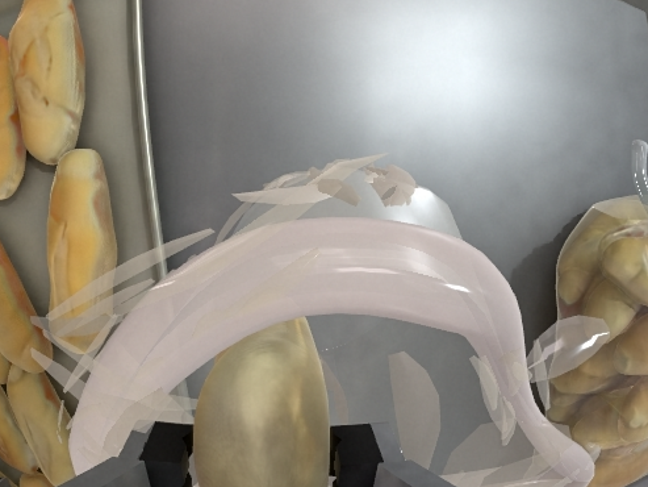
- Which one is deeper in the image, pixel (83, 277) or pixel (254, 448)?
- Pixel (83, 277)
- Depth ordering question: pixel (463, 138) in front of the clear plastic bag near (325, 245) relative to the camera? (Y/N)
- N
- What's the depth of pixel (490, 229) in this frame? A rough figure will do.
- 12 inches
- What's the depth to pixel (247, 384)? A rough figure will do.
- 3 inches
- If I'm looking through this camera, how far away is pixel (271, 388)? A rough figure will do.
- 3 inches
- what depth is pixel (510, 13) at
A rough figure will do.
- 11 inches
